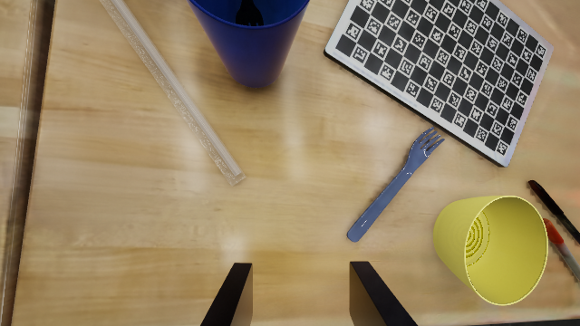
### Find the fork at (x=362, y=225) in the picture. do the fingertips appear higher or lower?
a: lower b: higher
a

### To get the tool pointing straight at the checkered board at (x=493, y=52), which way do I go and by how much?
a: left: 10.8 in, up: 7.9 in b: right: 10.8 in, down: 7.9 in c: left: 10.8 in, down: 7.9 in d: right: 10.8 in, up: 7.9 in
d

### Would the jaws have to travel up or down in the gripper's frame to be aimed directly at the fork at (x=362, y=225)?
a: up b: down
b

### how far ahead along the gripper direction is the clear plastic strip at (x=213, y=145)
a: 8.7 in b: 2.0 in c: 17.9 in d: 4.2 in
d

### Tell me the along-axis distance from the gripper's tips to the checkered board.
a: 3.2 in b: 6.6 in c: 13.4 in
b

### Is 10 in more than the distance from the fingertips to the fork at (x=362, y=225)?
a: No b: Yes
b

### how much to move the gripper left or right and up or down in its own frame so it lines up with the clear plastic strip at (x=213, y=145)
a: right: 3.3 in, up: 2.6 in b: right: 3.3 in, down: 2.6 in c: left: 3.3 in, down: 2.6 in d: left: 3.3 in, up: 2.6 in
d

